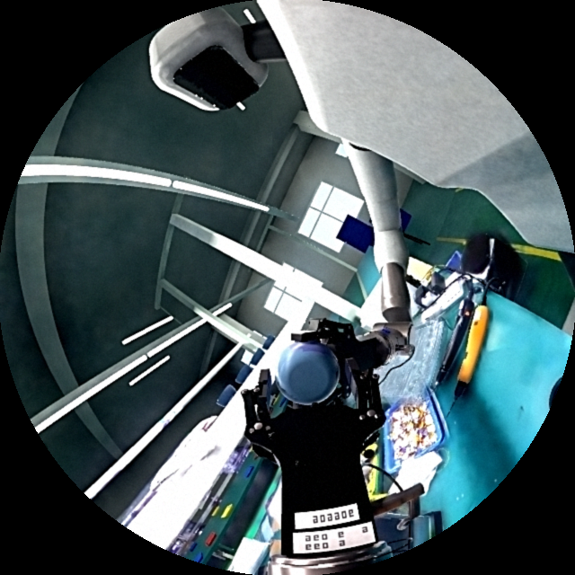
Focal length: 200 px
Query: Which way is the surface at (470,403) from the hand, and how far along each of the hand's axes, in centimetres?
Result: 35.4 to the right, 17.3 down, 0.6 forward
Query: Lateral offset, tool tip to the orange electric screwdriver at (480,328), in centimetres?
Result: 40.7 to the right
Query: To have my jaws aim straight at the surface at (381,262), which way in my camera view: up or down?
Result: up
